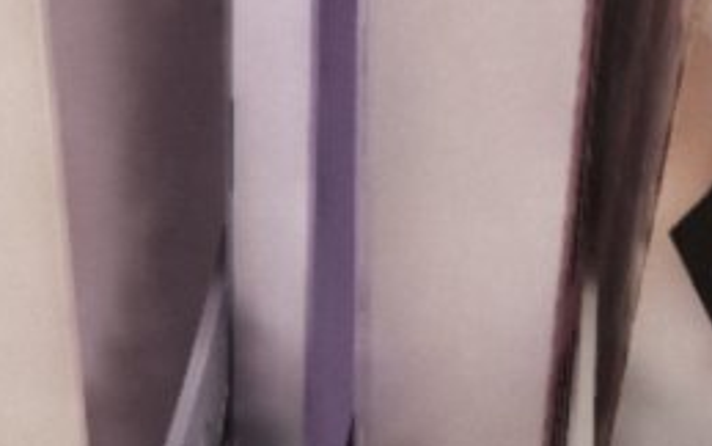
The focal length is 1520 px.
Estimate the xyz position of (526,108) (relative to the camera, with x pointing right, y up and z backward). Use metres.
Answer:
(0.032, 0.021, -0.284)

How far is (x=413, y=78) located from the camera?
281 millimetres

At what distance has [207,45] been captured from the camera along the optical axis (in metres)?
0.362

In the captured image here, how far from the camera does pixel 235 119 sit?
0.287 meters

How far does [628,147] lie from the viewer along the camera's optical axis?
13.58 inches

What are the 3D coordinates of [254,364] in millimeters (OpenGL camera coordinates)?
(-21, -30, -318)

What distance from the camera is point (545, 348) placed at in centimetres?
31.4

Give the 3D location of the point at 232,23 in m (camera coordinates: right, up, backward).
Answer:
(-0.022, 0.036, -0.277)

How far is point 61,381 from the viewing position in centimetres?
29.8

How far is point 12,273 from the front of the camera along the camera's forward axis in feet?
0.936

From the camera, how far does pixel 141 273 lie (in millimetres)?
329

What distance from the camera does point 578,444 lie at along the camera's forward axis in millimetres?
280

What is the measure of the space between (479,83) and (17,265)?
0.303 feet
